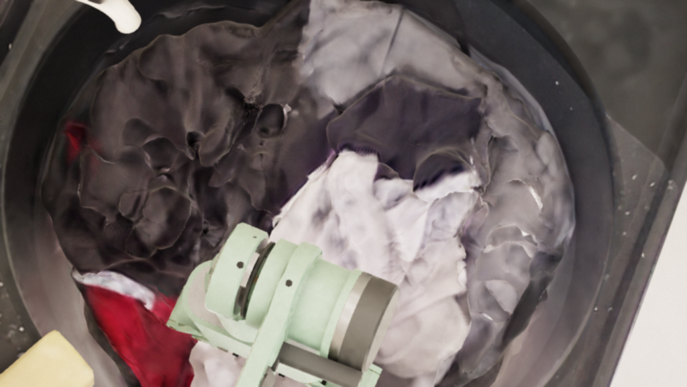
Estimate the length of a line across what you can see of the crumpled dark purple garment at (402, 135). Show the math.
True span: about 12.5 cm
Edge pixels: (335, 117), (488, 159)
Span in pixels = sqrt((488 - 335)^2 + (159 - 117)^2) = 159 px
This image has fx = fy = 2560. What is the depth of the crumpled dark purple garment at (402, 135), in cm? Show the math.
Distance = focal length * true span / span in pixels = 2560 * 12.5 / 159 = 201.3 cm
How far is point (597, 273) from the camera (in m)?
1.954
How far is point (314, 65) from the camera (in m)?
2.060
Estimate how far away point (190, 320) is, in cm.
178.5
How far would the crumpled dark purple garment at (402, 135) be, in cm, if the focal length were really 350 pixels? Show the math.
Distance = focal length * true span / span in pixels = 350 * 12.5 / 159 = 27.5 cm
